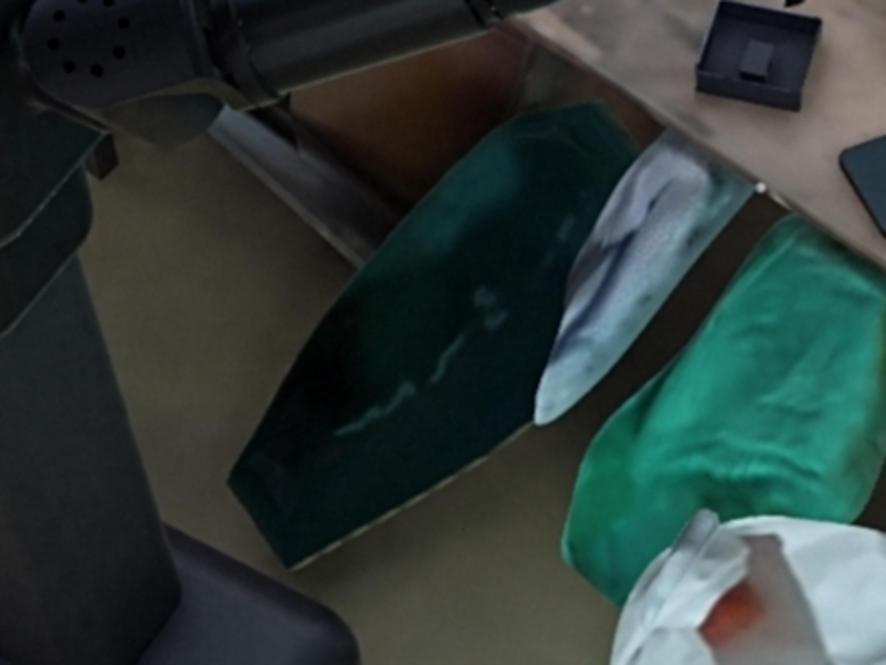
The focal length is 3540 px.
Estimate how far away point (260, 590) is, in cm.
298.7
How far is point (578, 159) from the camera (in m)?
3.16
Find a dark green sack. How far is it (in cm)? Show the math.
Position in the image: (481, 303)
Endpoints: (269, 545), (632, 136)
Span in the image = √((632 − 269)² + (545 − 136)²) = 547 px
Physical span ≈ 49.2 cm
Depth = focal length × physical span ÷ span in the image = 3540 × 49.2 ÷ 547 = 318.4 cm
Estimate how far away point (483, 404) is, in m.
3.17
